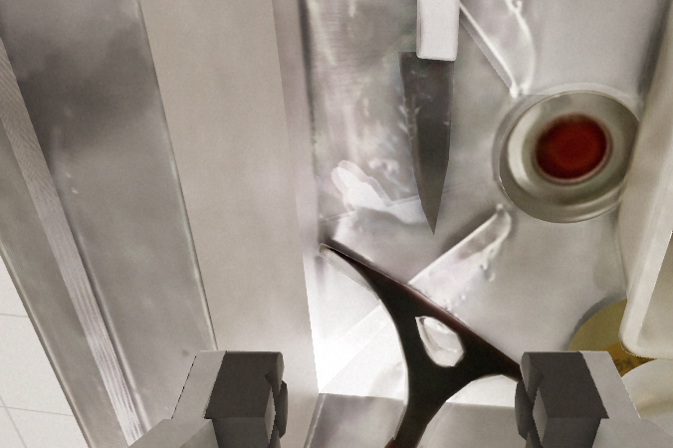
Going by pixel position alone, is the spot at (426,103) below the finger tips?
No.
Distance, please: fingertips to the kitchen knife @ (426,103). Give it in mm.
It's 327 mm.
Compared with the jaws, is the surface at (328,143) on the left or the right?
Going by the photo, left.
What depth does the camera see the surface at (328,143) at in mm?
Approximately 436 mm.
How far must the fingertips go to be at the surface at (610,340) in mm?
Distance is 384 mm.
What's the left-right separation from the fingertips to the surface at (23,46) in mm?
That's 145 mm left.
